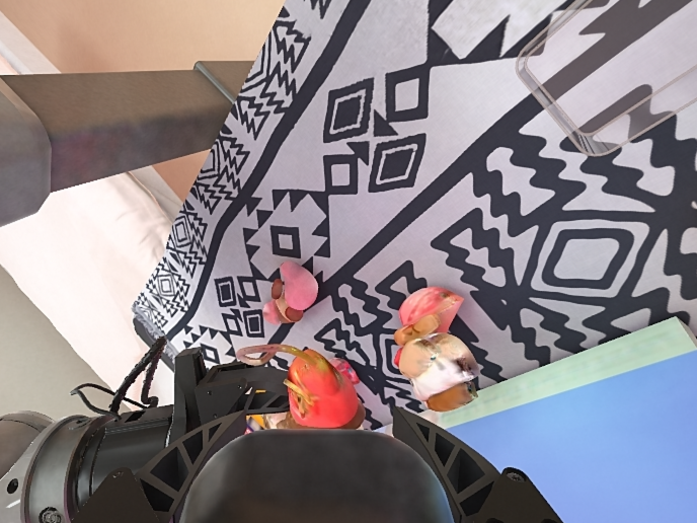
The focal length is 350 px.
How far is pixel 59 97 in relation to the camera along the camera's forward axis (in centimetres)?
36.5

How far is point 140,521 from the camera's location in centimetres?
9.2

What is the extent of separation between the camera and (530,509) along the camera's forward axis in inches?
4.19

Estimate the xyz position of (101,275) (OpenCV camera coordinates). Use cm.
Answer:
(-99.7, 5.7, 129.3)

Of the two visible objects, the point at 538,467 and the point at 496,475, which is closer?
the point at 496,475

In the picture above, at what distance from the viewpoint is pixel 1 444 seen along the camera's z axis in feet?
0.725

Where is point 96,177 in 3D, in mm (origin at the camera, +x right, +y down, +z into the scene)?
(-343, -112, 434)

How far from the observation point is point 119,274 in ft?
4.034

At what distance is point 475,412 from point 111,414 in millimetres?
411

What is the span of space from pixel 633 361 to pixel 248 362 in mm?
365

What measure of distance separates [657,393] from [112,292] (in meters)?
1.557

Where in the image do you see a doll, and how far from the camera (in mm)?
[294,278], 500 mm

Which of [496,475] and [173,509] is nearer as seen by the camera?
[173,509]

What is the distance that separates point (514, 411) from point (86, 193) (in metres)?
1.386

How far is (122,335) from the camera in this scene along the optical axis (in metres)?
1.459

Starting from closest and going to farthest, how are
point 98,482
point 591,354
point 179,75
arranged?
point 98,482
point 591,354
point 179,75

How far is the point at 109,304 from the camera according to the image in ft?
4.508

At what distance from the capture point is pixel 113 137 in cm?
40.6
